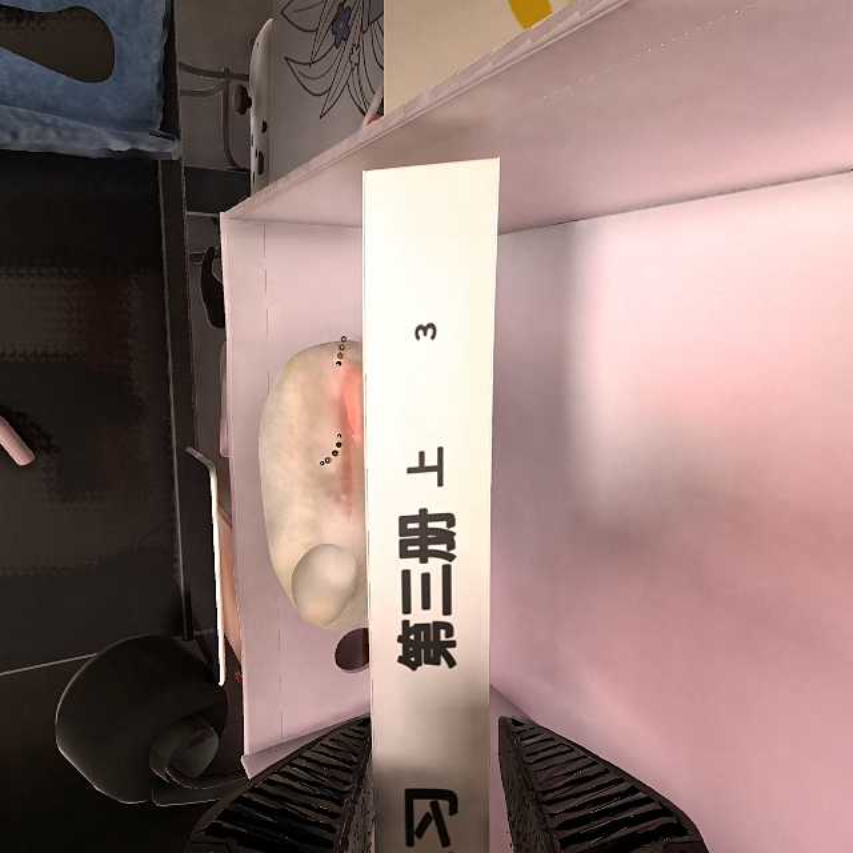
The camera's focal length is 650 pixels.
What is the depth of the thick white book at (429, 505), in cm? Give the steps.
True size ~ 2.2 cm
Edges: (365, 505), (490, 505)
Size in the image = 490 - 365 = 125 px
Depth = focal length * true size / size in the image = 650 * 2.2 / 125 = 11.4 cm
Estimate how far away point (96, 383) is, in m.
0.363
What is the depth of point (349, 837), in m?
0.109
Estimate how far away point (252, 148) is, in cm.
40.6
